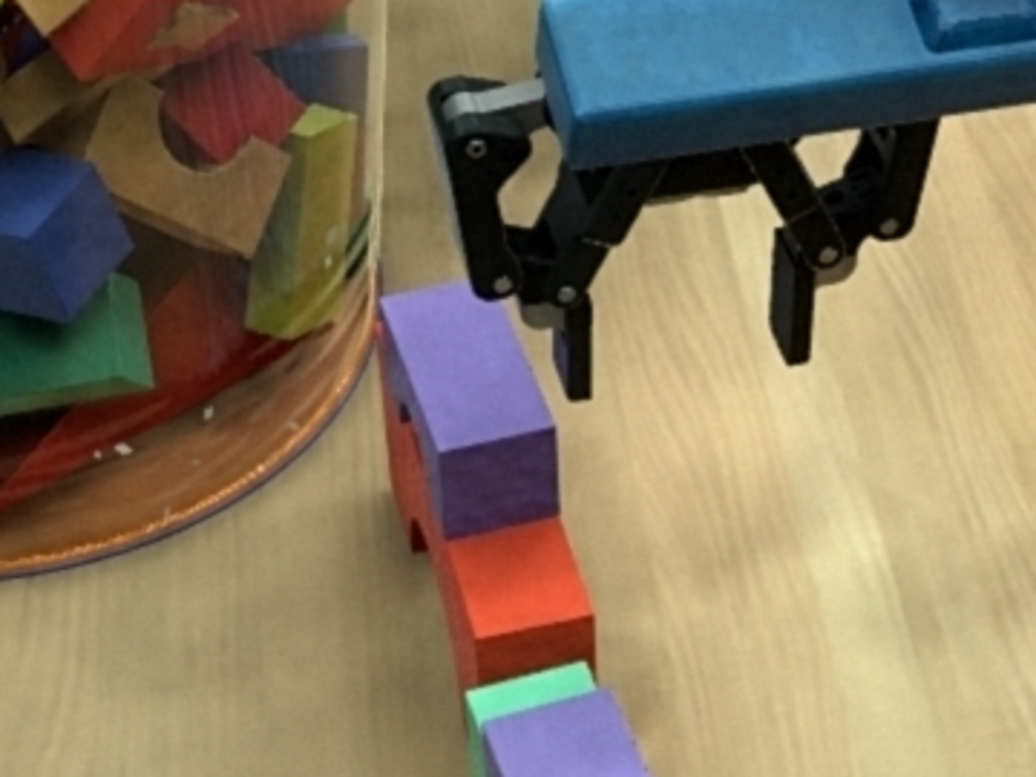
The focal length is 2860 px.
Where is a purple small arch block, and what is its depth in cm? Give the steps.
Location: (473, 467)
Opposite edges: (427, 288), (516, 526)
Apparent size = √((516 - 427)² + (526 - 288)²) = 254 px
Actual size ≈ 8.3 cm
Distance from the camera = focal length · actual size / apparent size = 2860 · 8.3 / 254 = 93.5 cm
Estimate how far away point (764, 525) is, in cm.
97.8
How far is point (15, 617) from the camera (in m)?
0.95
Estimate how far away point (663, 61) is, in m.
0.65
